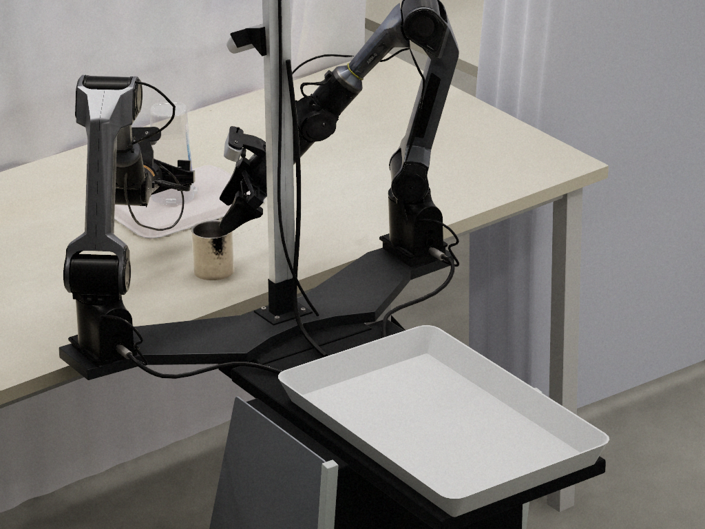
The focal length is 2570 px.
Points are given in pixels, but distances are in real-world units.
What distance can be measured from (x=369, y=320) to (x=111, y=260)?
0.455 metres

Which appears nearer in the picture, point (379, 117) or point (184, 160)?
point (184, 160)

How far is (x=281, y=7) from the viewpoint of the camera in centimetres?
393.2

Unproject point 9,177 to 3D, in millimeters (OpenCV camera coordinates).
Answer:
(-627, -160, 4713)

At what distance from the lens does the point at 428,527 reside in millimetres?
3949

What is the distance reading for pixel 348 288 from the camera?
13.916ft

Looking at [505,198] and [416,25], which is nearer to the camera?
[416,25]

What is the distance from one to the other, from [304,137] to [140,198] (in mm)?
291

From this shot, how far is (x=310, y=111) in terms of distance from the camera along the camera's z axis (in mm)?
4218

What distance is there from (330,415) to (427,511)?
25.1cm

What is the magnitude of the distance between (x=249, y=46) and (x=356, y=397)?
1.859 ft

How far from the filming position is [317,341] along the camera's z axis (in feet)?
13.498

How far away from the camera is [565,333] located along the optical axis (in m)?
4.871

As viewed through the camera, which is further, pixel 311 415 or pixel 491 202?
pixel 491 202

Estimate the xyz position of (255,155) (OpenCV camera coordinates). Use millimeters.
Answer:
(-165, -185, 4362)

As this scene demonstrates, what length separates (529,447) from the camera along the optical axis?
3.807 metres

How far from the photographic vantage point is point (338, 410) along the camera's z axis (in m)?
3.911
